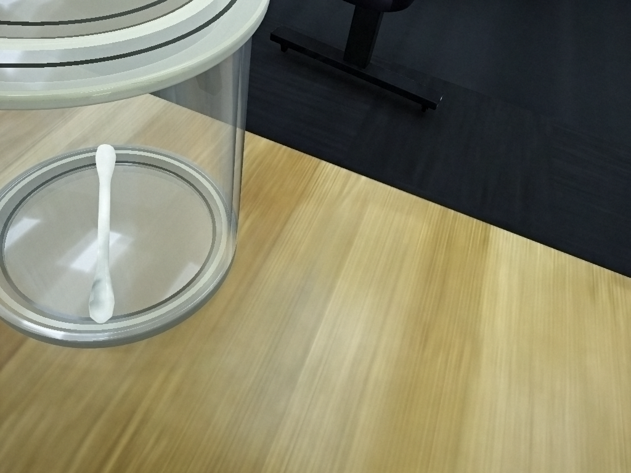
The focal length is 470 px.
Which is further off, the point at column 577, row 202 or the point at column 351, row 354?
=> The point at column 577, row 202.
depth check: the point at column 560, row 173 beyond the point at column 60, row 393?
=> Yep.
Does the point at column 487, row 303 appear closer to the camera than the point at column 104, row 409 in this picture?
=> Nope.
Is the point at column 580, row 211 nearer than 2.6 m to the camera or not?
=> Yep.
